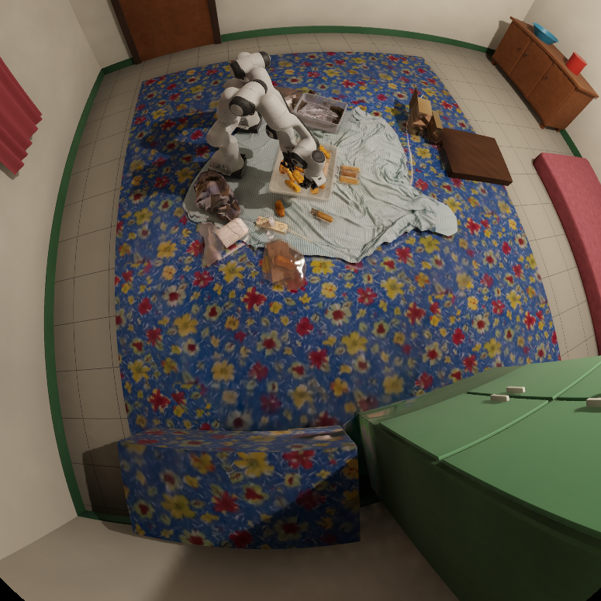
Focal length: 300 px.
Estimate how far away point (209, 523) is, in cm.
82.2
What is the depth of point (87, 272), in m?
1.550
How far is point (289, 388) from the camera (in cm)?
143.8
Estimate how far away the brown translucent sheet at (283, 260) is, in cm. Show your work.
Real span ≈ 25.1 cm
Edge pixels: (281, 286), (286, 241)
Apparent span = √((286 − 281)² + (286 − 241)²) = 45 px
Depth = focal length × real span ÷ apparent span = 300 × 25.1 ÷ 45 = 167.3 cm
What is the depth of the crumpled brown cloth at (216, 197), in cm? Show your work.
Real span ≈ 20.5 cm
Edge pixels: (210, 211), (226, 180)
Apparent span = √((226 − 210)² + (211 − 180)²) = 35 px
Depth = focal length × real span ÷ apparent span = 300 × 20.5 ÷ 35 = 175.7 cm
